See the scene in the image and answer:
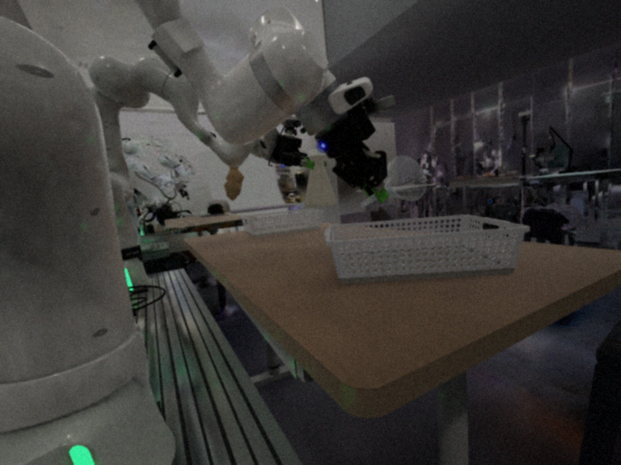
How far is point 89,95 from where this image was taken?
0.661 feet

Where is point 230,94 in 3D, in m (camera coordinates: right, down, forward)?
(-0.107, -0.183, 0.403)

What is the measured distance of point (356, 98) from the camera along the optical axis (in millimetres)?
474

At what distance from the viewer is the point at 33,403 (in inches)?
9.08

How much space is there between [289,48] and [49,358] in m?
0.388

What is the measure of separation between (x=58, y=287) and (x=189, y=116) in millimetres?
829

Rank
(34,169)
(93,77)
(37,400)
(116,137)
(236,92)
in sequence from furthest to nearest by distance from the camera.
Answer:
(116,137) > (93,77) > (236,92) > (37,400) > (34,169)

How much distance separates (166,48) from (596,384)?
101.6cm

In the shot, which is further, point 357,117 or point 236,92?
point 357,117

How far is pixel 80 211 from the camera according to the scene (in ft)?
0.727

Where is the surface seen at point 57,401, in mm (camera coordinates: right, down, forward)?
(-197, 132, 237)

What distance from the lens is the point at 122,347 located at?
0.275 m

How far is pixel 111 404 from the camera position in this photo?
0.265 meters

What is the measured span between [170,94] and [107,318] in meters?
0.854

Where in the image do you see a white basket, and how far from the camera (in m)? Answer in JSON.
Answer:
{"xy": [354, 261], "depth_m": 0.474}

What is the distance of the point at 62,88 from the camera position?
0.599 feet

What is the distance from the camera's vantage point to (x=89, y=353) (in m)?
0.253

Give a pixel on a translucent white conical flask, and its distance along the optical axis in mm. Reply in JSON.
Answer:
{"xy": [322, 198], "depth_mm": 877}

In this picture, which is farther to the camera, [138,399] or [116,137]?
[116,137]
